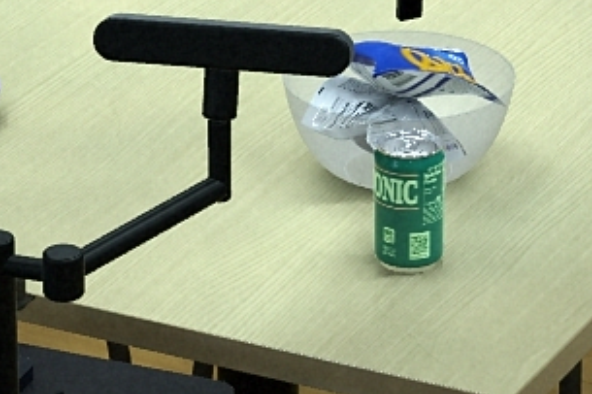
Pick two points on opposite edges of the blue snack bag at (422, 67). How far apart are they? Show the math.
Real size ≈ 4.6 cm
Opposite edges: (420, 98), (425, 47)
Size in the image = √((425 − 420)² + (98 − 47)²) = 51 px
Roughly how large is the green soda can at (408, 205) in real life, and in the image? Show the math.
Real size ≈ 11.5 cm
Opposite edges: (408, 130), (408, 271)
Size in the image = 271 − 130 = 141 px
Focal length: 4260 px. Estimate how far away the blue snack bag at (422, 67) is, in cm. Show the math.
Distance from the camera = focal length × real size ÷ size in the image = 4260 × 4.6 ÷ 51 = 384.2 cm
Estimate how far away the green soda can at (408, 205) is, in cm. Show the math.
Distance from the camera = focal length × real size ÷ size in the image = 4260 × 11.5 ÷ 141 = 347.4 cm
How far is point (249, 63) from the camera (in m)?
2.86
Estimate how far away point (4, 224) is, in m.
3.56
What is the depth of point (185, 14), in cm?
398.5
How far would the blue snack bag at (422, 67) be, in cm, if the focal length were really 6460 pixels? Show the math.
Distance from the camera = focal length × real size ÷ size in the image = 6460 × 4.6 ÷ 51 = 582.7 cm
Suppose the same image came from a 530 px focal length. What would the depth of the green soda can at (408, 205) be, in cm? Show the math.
Distance from the camera = focal length × real size ÷ size in the image = 530 × 11.5 ÷ 141 = 43.2 cm
